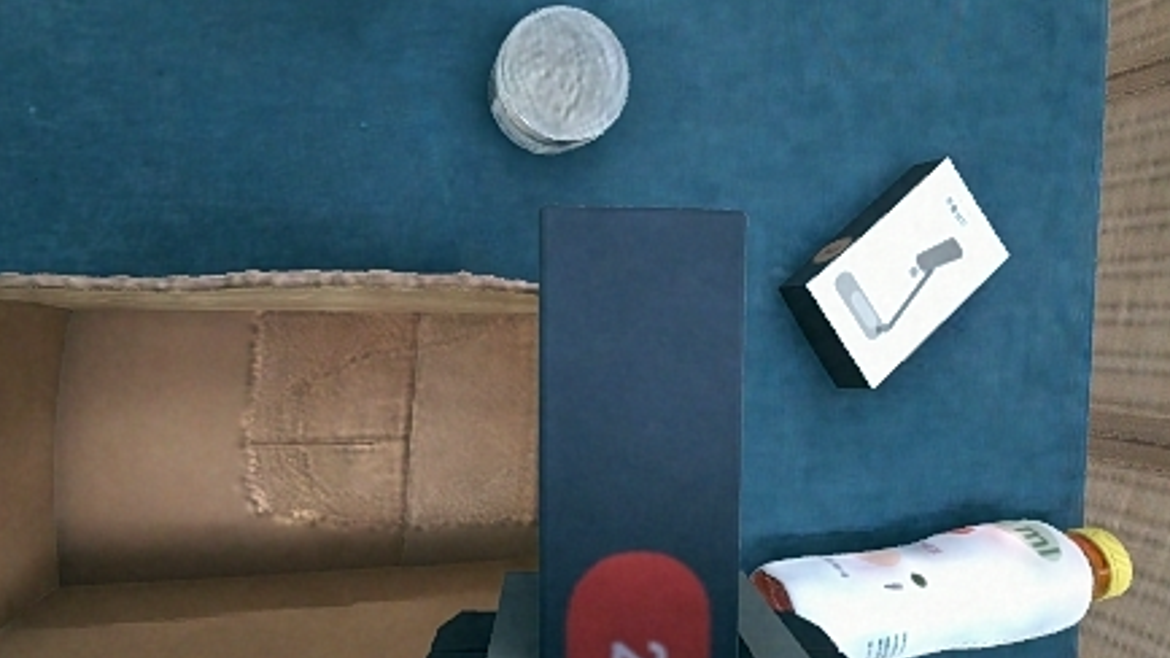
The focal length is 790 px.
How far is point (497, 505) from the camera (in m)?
0.39
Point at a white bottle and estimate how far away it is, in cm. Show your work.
Pixel: (998, 586)
Edges: (923, 539), (943, 649)
Apparent size = sqrt((943 - 923)**2 + (649 - 539)**2) = 112 px
Physical size ~ 5.6 cm
Depth = focal length * physical size / apparent size = 790 * 5.6 / 112 = 39.5 cm
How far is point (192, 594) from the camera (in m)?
0.34
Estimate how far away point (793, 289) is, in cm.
41.3
